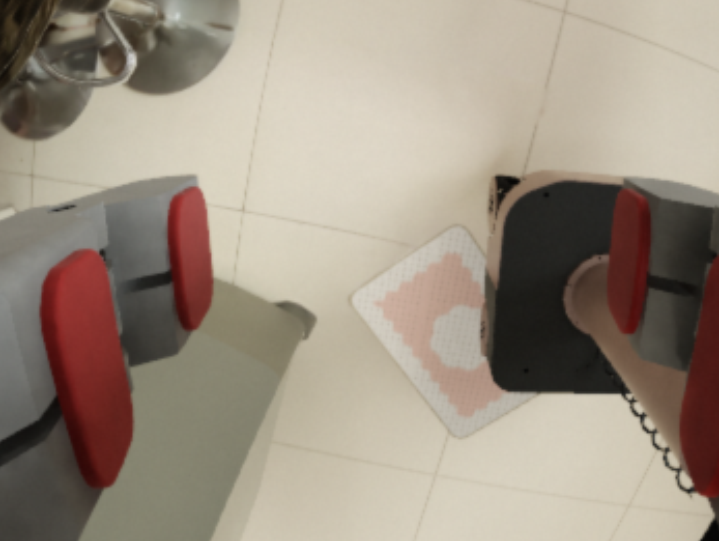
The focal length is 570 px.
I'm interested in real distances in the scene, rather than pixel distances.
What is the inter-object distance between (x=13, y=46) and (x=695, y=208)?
0.801m

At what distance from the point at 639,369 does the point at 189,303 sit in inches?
32.18

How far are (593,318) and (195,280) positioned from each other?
40.06 inches

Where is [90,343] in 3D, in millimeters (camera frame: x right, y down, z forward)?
(-35, 9, 69)

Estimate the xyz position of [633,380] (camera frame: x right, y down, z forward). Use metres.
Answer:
(0.424, 0.162, 0.803)

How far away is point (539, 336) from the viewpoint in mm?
1220

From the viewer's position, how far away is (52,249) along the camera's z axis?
0.213ft

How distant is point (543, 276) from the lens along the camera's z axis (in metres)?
1.183

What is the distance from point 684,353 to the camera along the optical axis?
0.331ft

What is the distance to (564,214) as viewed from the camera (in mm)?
1142

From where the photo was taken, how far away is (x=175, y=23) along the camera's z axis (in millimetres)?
1281

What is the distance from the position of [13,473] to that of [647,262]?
113 mm

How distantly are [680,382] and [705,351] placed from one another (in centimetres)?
72.2

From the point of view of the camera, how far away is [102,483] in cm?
6.6

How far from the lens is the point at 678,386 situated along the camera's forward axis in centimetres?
66.6

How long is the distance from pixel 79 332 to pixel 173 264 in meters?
0.051

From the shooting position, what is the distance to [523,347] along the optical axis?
1231 mm

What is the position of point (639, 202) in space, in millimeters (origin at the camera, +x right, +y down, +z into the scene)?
(57, -16, 108)
